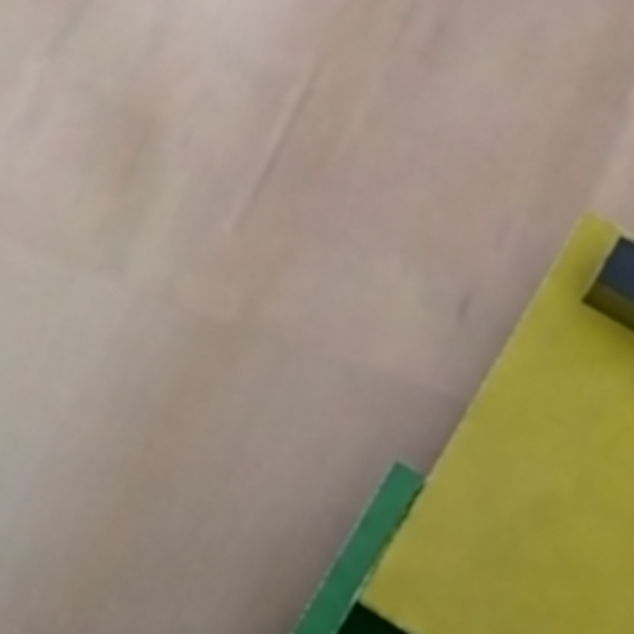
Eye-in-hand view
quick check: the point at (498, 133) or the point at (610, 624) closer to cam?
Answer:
point at (610, 624)
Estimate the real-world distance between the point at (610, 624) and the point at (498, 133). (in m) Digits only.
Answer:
0.071
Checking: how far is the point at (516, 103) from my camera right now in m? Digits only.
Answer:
0.181
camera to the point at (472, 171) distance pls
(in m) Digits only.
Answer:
0.178
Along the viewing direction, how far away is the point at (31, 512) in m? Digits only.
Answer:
0.166
